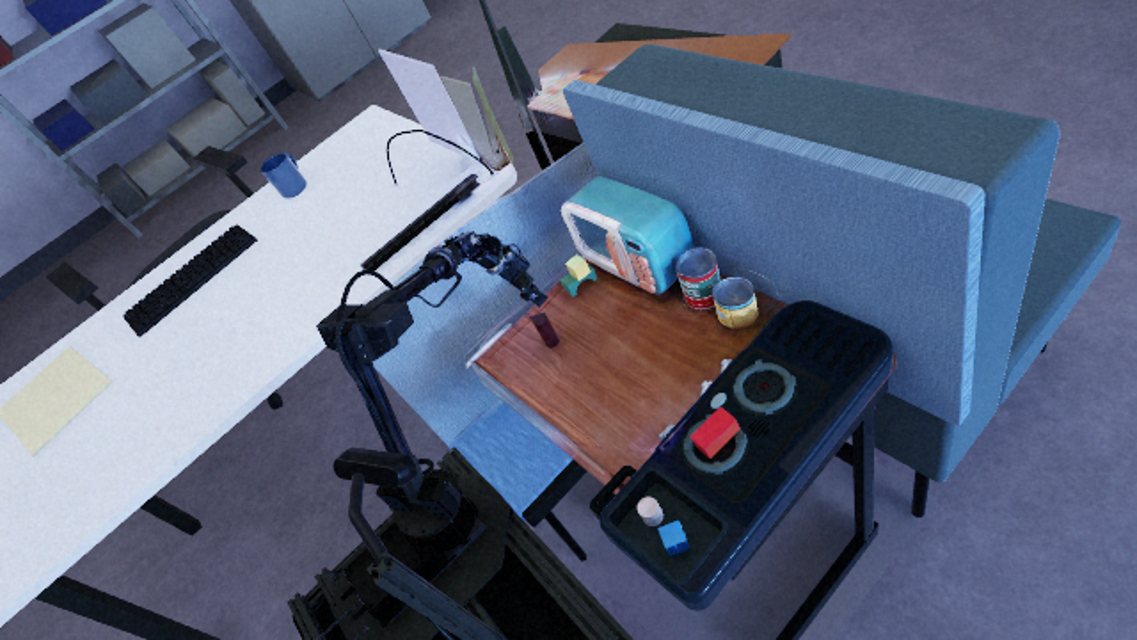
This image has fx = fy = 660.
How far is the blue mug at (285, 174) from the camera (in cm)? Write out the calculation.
Physical span ~ 12.7 cm
Edge pixels: (270, 156), (301, 193)
Span in pixels = sqrt((301 - 270)**2 + (193 - 156)**2) = 48 px
Depth = focal length * physical span / span in pixels = 660 * 12.7 / 48 = 174.6 cm
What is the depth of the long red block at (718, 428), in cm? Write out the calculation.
Physical span ~ 6.3 cm
Edge pixels: (698, 449), (731, 416)
Span in pixels = sqrt((731 - 698)**2 + (449 - 416)**2) = 47 px
Depth = focal length * physical span / span in pixels = 660 * 6.3 / 47 = 88.5 cm
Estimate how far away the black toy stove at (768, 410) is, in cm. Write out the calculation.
Physical span ~ 47.0 cm
Edge pixels: (639, 566), (849, 315)
Span in pixels = sqrt((849 - 639)**2 + (566 - 315)**2) = 327 px
Depth = focal length * physical span / span in pixels = 660 * 47.0 / 327 = 94.9 cm
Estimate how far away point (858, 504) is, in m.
1.290
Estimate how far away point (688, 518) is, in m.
0.892
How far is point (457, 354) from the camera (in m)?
1.386
